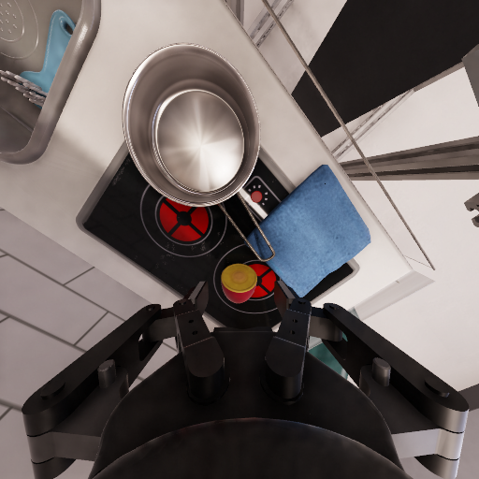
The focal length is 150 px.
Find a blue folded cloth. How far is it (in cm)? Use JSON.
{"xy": [304, 254], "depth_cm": 17.1}
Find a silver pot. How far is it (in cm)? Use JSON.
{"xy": [213, 106], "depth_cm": 12.6}
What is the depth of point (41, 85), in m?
0.160
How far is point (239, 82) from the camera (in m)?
0.100
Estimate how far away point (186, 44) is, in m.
0.092
